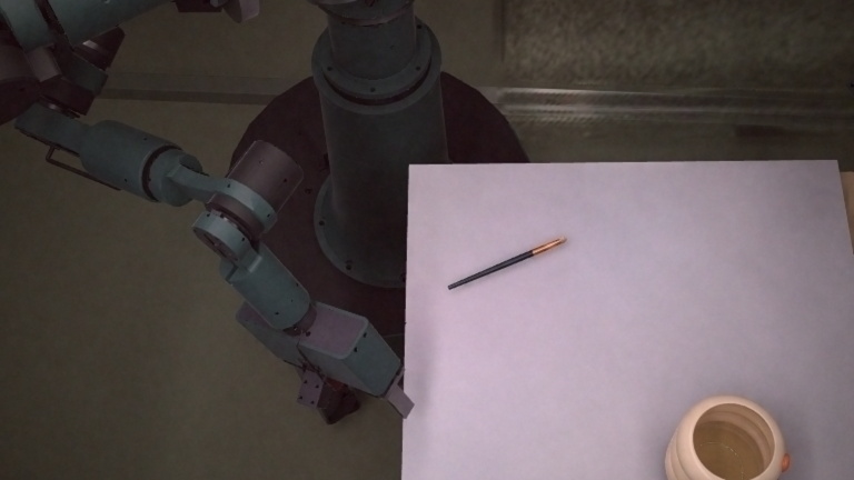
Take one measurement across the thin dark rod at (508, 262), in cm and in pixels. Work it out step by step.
True size ≈ 14.7 cm
Edges: (448, 288), (567, 238)
Apparent size = √((567 - 448)² + (288 - 238)²) = 129 px
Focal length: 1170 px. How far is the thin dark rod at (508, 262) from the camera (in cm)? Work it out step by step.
Distance from the camera = focal length · true size / apparent size = 1170 · 14.7 / 129 = 133.3 cm
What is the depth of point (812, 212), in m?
1.336
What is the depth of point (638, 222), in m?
1.338
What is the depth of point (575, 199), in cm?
135.5
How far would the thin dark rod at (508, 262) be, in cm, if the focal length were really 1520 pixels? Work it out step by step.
Distance from the camera = focal length · true size / apparent size = 1520 · 14.7 / 129 = 173.2 cm
